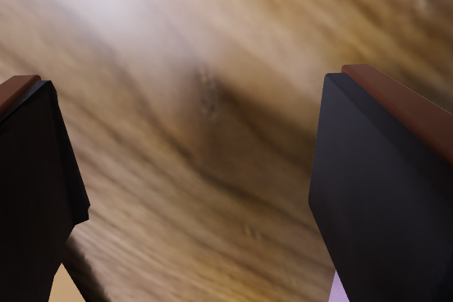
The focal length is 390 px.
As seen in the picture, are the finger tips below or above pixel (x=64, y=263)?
Above

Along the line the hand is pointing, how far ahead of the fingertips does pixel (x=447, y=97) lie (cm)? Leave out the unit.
3.1

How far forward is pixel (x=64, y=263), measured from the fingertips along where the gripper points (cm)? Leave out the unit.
3.5

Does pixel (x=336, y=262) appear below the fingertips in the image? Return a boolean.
True

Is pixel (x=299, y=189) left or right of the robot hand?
right

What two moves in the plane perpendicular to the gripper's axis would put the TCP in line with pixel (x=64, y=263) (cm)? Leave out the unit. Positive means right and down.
-4.3, 6.3

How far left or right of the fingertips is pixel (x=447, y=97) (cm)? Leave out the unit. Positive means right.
6.3

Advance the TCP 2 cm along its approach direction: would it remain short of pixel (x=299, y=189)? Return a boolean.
True

